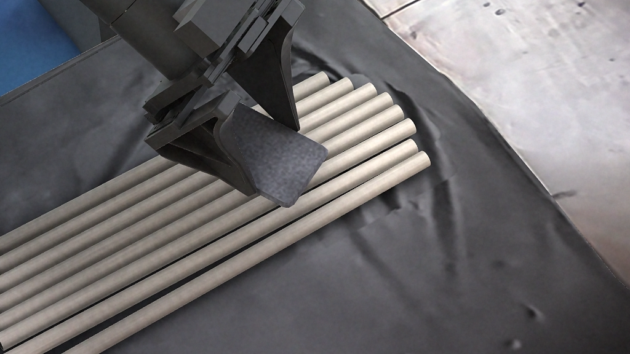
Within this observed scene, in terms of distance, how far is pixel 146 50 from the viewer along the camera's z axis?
1.19 m

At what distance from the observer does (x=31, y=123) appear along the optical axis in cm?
135.9

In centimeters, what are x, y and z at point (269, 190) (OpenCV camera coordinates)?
(-3.2, 1.0, 125.7)

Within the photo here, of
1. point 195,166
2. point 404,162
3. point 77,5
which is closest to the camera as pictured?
point 195,166

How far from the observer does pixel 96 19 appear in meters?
1.81

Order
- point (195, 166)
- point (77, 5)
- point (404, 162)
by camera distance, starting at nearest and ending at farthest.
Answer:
point (195, 166), point (404, 162), point (77, 5)

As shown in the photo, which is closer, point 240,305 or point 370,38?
point 240,305

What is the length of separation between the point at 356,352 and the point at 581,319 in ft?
0.53

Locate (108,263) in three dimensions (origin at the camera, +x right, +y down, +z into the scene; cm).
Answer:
(-14.7, 6.2, 127.6)

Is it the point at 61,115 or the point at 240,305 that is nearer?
the point at 240,305

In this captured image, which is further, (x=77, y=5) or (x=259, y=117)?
(x=77, y=5)

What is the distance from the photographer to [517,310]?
4.194 feet

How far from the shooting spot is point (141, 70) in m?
1.39

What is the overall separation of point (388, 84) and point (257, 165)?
16.7 cm

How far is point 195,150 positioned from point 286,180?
0.246ft

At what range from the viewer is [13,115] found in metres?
1.36

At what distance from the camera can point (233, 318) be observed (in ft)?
4.17

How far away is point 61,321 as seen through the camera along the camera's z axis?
126.5 centimetres

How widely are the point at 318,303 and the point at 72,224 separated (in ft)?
0.61

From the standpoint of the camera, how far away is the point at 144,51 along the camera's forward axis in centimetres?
119.3

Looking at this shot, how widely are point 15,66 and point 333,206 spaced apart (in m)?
0.68

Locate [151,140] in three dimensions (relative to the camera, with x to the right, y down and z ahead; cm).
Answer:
(-11.2, -2.5, 122.5)

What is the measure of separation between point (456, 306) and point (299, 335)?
11.4 centimetres
